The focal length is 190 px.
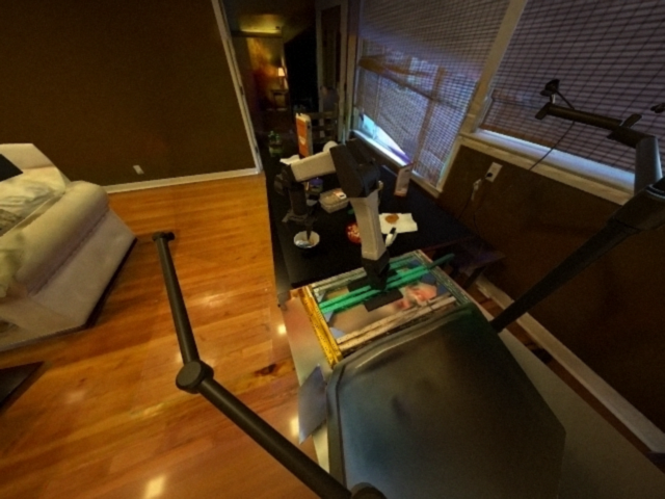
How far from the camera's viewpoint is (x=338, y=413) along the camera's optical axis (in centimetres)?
32.0

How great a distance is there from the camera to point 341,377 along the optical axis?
1.182 ft

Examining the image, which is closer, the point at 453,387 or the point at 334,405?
the point at 334,405

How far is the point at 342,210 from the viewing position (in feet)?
3.807

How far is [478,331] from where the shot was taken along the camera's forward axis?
1.410 ft

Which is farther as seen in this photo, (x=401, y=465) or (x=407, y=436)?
(x=407, y=436)

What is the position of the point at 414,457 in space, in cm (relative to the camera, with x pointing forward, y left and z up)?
(28.5, -11.9, -30.5)

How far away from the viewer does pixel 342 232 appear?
101.3 centimetres

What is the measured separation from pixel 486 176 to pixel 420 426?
1.674 metres

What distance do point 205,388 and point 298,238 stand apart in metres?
0.691

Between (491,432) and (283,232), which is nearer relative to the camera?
(491,432)

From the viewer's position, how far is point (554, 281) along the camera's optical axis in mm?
436

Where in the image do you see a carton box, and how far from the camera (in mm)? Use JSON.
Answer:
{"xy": [303, 128], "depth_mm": 1629}

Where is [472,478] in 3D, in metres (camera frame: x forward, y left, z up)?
(0.271, -0.195, -0.319)

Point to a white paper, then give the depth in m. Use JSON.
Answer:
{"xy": [406, 224], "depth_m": 1.056}

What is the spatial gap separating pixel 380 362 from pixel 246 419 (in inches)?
9.52

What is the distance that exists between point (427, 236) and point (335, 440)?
3.007ft

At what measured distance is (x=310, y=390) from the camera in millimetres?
473

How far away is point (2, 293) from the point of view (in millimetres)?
1037
